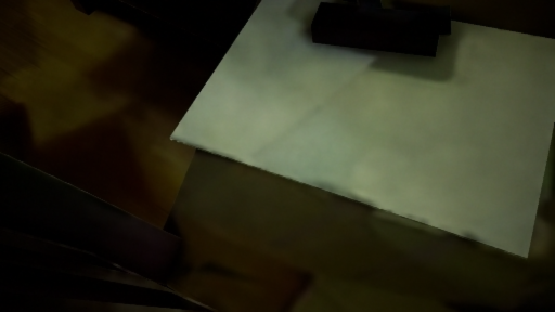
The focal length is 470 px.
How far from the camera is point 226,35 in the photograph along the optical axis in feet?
3.089

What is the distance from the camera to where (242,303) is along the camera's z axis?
33.6 centimetres

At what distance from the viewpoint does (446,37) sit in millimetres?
444

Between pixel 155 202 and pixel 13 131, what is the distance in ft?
1.459

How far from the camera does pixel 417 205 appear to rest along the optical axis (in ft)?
1.162

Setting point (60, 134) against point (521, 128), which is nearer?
point (521, 128)

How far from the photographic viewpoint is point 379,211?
35.9 centimetres

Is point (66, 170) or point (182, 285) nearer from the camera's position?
point (182, 285)

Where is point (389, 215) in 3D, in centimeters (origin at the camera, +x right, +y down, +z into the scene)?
(8.5, 4.5, 35.7)

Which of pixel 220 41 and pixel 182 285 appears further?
pixel 220 41

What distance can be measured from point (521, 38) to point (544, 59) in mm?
30

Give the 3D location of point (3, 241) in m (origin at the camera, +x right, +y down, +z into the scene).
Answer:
(-0.112, 0.035, 0.192)

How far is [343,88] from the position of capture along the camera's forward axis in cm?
42.8

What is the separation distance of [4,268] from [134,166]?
90.8 centimetres

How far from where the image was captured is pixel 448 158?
1.221 feet

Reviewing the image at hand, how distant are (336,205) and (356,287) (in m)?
0.066

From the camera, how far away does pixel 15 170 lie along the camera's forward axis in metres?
0.203
